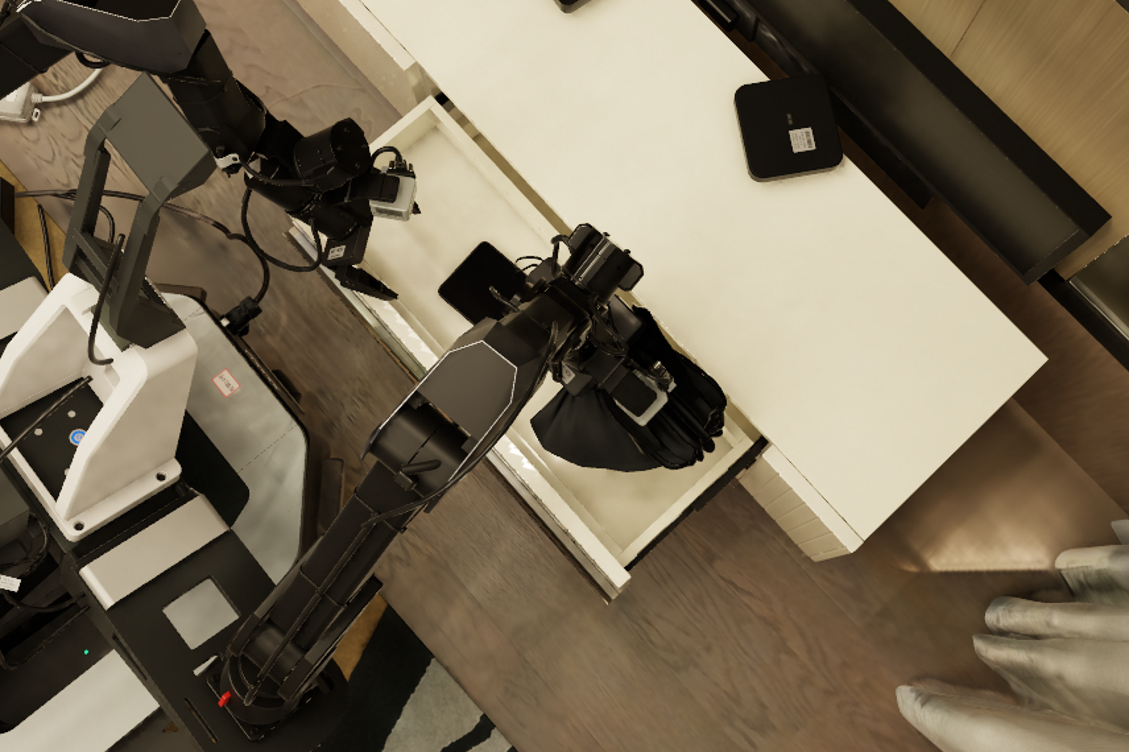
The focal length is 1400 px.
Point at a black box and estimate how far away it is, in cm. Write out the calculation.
Pixel: (802, 116)
Opposite edges: (778, 79), (797, 176)
Apparent size = sqrt((797 - 778)^2 + (176 - 79)^2) = 99 px
Real size: about 11.6 cm
Depth = focal length * real size / apparent size = 1400 * 11.6 / 99 = 164.0 cm
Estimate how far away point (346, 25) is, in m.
1.738
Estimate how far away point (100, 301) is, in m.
1.179
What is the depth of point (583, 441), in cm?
149.2
